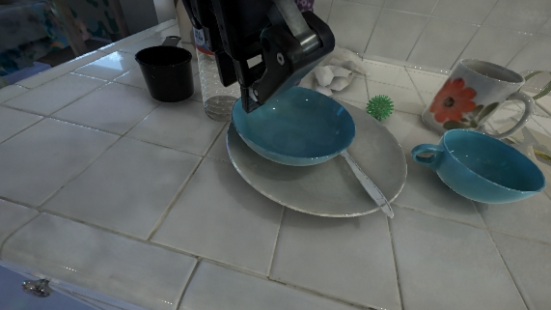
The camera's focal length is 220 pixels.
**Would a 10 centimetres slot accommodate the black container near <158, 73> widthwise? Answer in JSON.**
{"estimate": true}

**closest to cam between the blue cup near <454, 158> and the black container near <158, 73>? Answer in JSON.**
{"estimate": "blue cup"}

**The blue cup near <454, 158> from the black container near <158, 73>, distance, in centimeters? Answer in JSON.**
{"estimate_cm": 38.2}

